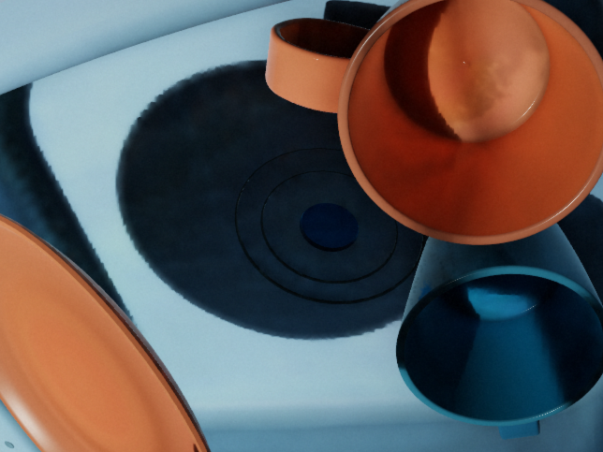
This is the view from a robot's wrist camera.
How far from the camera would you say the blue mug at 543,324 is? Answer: 18.4 centimeters
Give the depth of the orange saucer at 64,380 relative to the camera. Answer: 14.0 centimeters
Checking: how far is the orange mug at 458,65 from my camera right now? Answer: 15.4 centimeters
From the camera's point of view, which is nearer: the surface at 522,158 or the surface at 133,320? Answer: The surface at 522,158
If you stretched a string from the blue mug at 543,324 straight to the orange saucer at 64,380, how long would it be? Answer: 14.1 centimeters
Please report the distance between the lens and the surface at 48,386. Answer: 14.9 centimeters
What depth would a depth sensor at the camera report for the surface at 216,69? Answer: 16.9 centimeters
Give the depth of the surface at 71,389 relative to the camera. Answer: 14.0 centimeters
